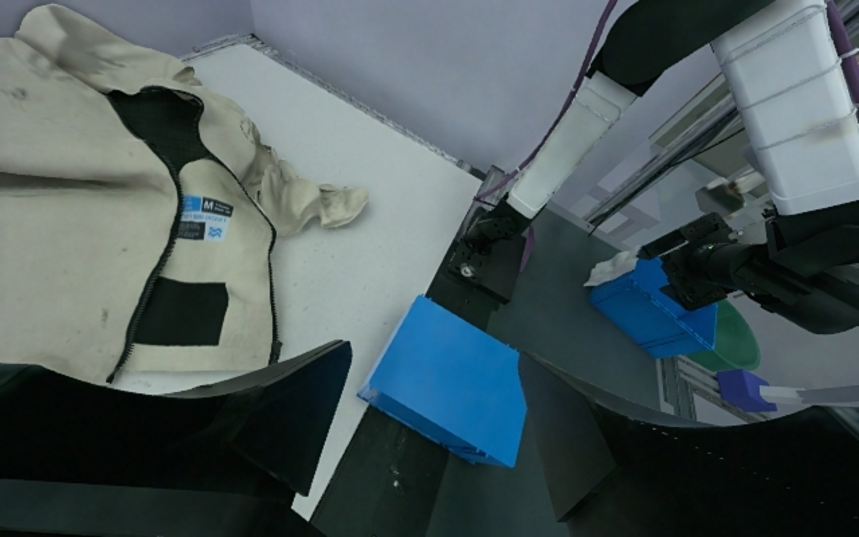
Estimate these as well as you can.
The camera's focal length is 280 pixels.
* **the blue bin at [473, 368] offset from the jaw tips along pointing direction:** 4.3 inches.
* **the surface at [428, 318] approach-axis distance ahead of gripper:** 6.2 inches.
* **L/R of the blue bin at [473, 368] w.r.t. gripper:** Right.
